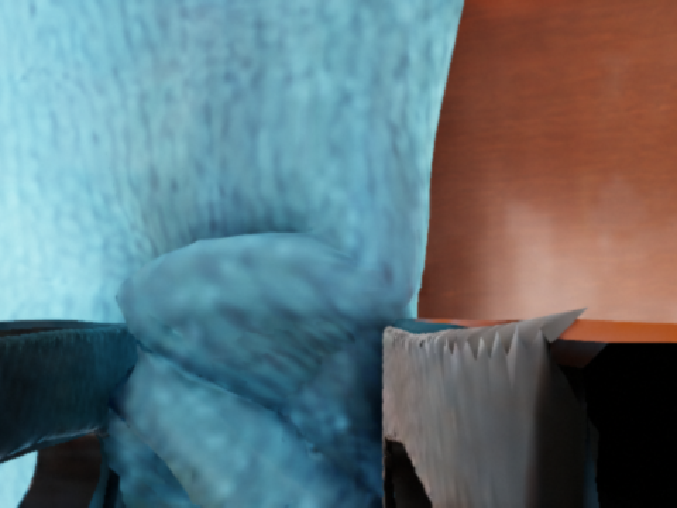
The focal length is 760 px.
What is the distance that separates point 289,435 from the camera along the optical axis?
2.76 inches

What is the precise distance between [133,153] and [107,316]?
2.0 centimetres

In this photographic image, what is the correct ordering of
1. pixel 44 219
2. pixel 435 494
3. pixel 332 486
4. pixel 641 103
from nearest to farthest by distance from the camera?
pixel 435 494, pixel 332 486, pixel 44 219, pixel 641 103

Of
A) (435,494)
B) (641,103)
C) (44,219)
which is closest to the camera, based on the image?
(435,494)

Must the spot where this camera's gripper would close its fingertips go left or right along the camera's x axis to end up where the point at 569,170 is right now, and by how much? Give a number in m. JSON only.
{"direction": "right", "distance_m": 0.045}

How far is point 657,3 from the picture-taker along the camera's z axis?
0.377ft

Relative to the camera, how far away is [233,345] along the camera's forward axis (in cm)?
6.7

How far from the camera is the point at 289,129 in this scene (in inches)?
2.93

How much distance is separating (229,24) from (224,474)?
4.4 centimetres

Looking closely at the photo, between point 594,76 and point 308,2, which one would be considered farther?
point 594,76

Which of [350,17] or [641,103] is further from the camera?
[641,103]

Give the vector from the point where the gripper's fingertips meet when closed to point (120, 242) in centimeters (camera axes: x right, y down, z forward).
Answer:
(-1.7, -1.5, 0.5)

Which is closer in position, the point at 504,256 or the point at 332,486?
the point at 332,486

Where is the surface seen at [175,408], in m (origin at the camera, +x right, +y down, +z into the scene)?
(-0.014, 0.013, 0.065)

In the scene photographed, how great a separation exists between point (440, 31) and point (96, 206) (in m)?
0.043

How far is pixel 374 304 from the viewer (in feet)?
0.228

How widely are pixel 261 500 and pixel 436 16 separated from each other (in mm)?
51

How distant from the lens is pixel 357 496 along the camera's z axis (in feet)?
0.237

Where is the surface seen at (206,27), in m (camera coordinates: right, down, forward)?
(-0.014, -0.023, 0.078)

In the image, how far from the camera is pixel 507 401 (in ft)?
0.070

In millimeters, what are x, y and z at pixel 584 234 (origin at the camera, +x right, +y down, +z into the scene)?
(40, -3, 121)

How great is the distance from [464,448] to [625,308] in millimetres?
101

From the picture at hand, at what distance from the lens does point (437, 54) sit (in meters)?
0.081

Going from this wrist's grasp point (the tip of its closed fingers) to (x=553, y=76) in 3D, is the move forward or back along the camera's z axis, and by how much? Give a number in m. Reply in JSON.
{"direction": "forward", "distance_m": 0.037}

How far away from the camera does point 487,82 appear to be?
0.400 feet

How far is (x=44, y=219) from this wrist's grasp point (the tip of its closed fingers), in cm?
3.3
